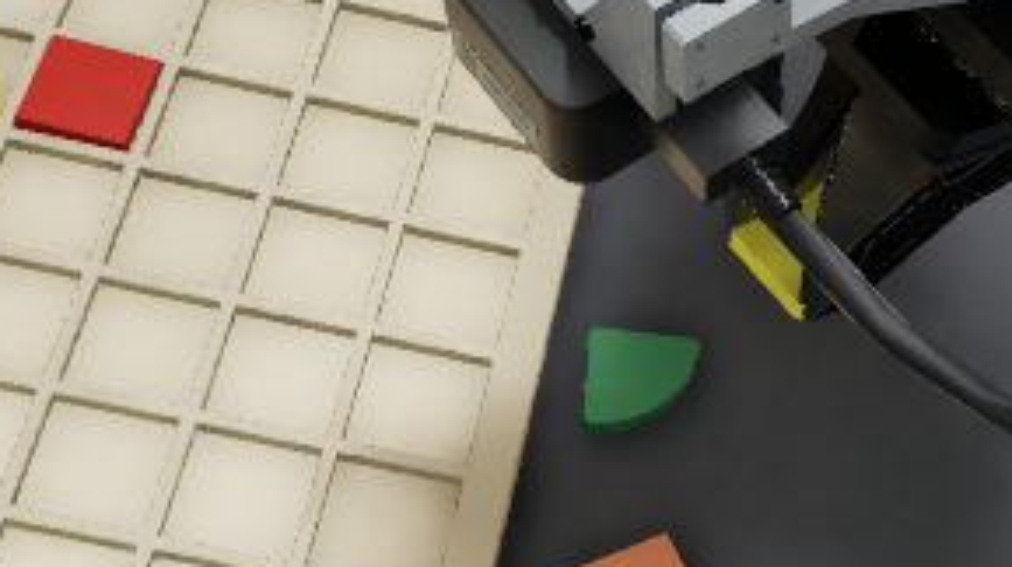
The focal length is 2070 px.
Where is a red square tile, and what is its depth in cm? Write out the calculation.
Pixel: (71, 89)
Edge pixels: (32, 80), (146, 108)
Apparent size = √((146 − 32)² + (108 − 80)²) = 117 px
Physical size ≈ 2.6 cm
Depth = focal length × physical size ÷ apparent size = 2070 × 2.6 ÷ 117 = 46.0 cm
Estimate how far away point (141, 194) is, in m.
0.459
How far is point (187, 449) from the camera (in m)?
0.425
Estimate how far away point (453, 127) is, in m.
0.480
